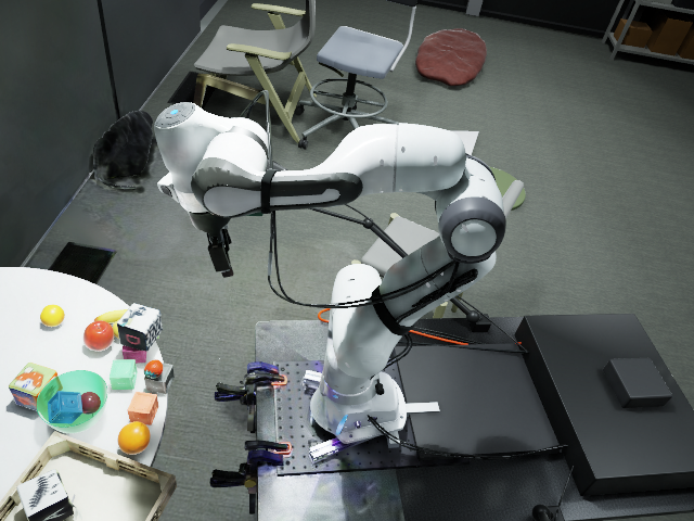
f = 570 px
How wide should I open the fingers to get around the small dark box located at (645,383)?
Close to 0.4 feet.
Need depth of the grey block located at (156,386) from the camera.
Close to 4.8 feet.
